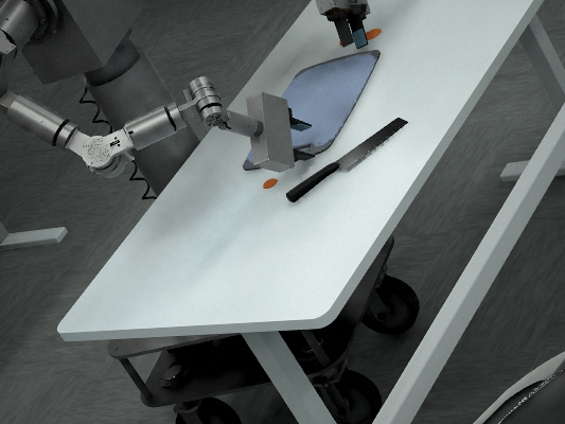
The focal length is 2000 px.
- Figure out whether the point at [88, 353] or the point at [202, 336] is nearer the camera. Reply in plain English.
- Comparing the point at [202, 336] and the point at [88, 353], the smaller distance from the camera belongs to the point at [202, 336].
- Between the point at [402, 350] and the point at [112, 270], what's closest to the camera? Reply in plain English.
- Of the point at [402, 350] and the point at [112, 270], the shallower in depth is the point at [112, 270].
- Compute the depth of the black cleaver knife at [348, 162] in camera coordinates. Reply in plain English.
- The black cleaver knife at [348, 162] lies at roughly 417 cm from the camera.
